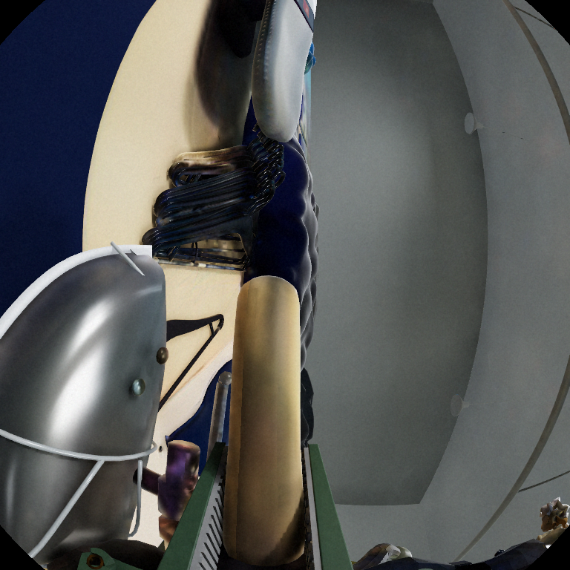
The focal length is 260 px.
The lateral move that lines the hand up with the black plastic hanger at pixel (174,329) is 15.5 cm to the left.
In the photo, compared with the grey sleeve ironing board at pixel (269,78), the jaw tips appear lower.
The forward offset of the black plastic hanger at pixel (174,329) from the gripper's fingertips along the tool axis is 25.0 cm.
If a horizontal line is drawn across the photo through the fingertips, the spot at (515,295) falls above it.
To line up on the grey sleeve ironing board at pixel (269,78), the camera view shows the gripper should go up.
